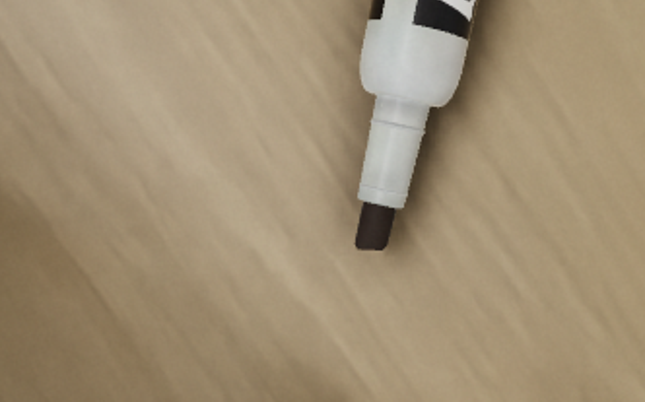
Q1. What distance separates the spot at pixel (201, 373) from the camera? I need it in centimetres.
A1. around 18.2 cm

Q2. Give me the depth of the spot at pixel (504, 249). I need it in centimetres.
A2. around 18.1 cm

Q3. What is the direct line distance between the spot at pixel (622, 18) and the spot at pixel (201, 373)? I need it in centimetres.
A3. around 9.8 cm

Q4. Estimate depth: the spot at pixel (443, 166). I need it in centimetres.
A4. around 18.0 cm

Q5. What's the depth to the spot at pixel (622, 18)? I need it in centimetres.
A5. around 17.8 cm

